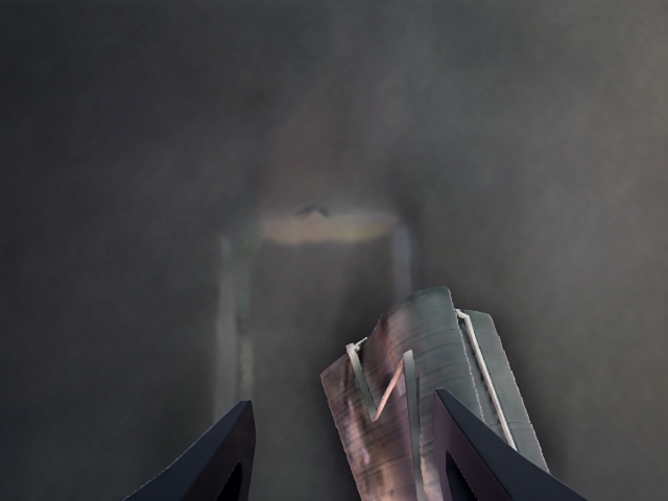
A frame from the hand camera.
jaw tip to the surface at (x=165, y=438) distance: 103 mm.
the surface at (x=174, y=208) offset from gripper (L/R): 81 mm to the left.
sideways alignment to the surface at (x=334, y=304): 3 mm to the left.
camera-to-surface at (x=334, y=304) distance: 181 mm.
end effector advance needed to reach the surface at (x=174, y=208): 101 mm.
